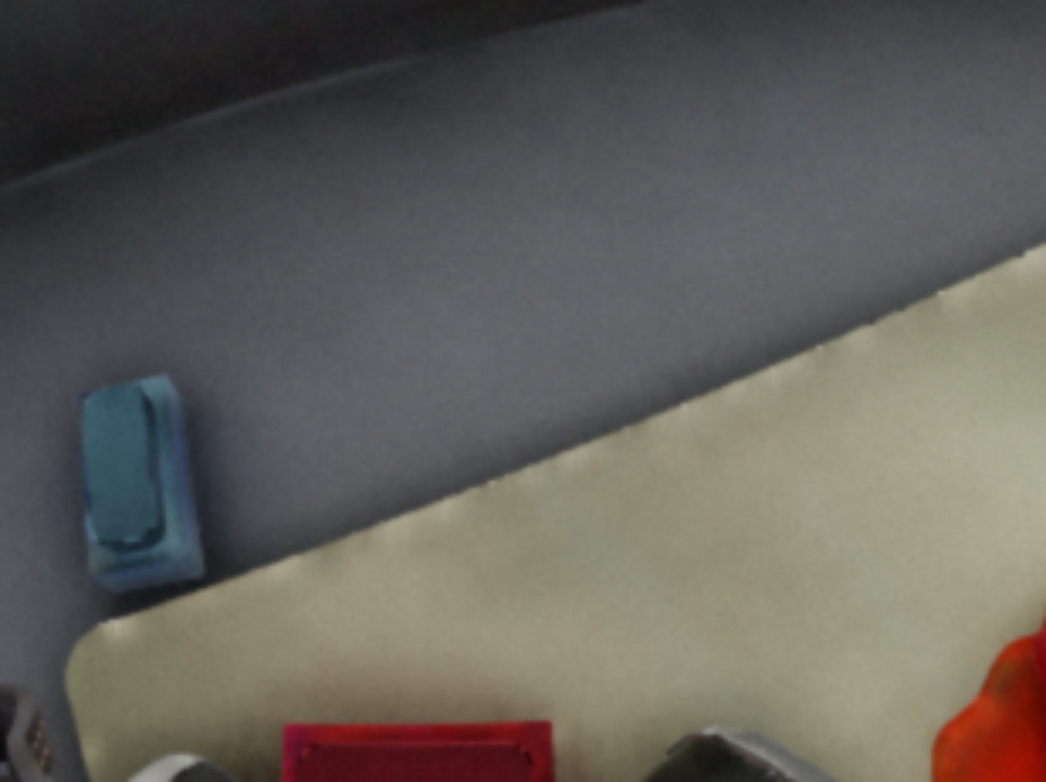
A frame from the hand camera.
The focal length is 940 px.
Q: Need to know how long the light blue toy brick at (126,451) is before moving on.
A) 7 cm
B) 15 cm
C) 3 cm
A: C
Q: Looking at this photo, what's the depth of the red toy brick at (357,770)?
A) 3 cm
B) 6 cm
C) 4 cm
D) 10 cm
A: D
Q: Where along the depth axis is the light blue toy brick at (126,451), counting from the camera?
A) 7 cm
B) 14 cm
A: B
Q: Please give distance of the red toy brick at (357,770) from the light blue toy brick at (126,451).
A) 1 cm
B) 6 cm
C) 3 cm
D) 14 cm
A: B
